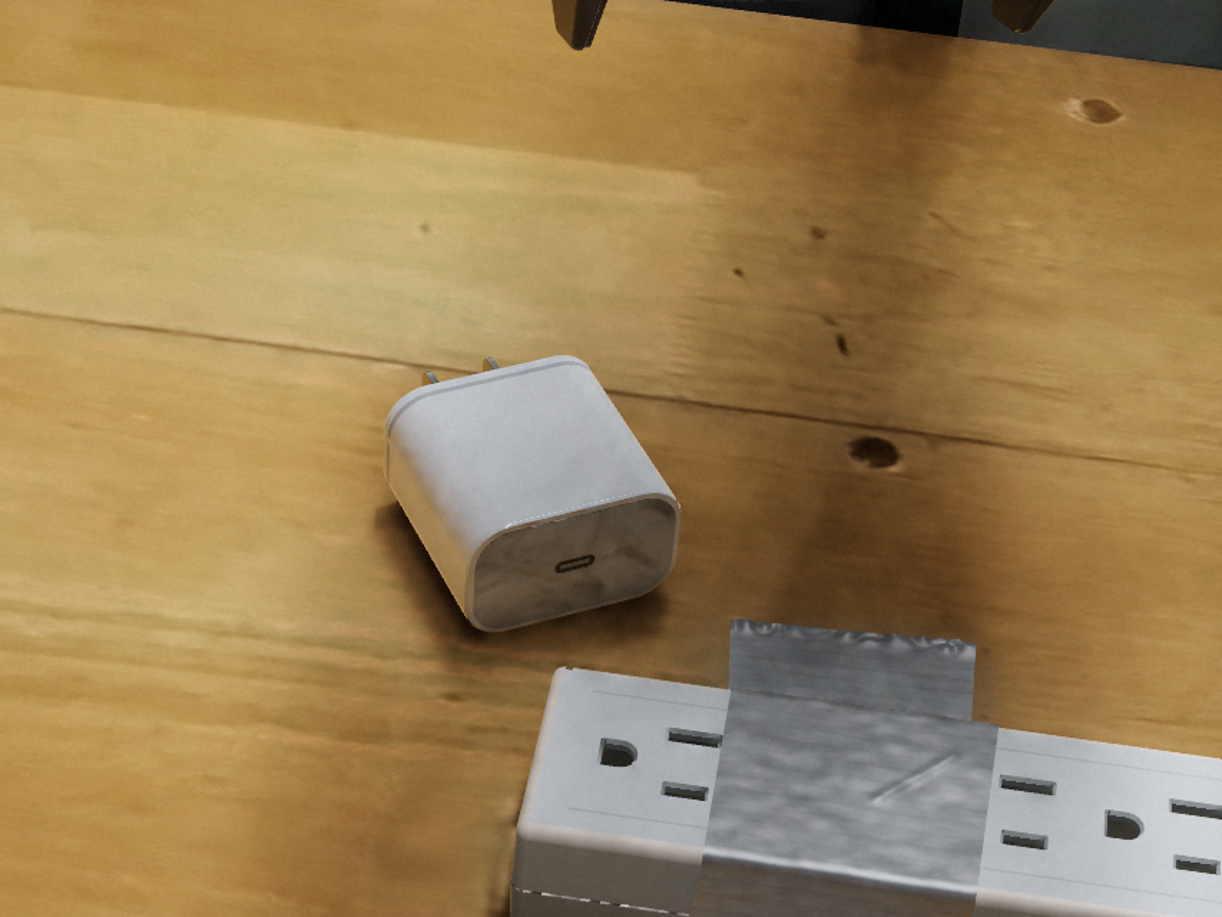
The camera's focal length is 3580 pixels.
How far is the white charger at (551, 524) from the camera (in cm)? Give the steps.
Real span ≈ 5.0 cm
Edge pixels: (466, 377), (599, 607)
Apparent span = √((599 − 466)² + (607 − 377)²) = 266 px
Depth = focal length × real span / apparent span = 3580 × 5.0 / 266 = 67.3 cm
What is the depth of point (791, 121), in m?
0.787
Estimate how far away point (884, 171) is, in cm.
77.5
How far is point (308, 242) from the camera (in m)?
0.747
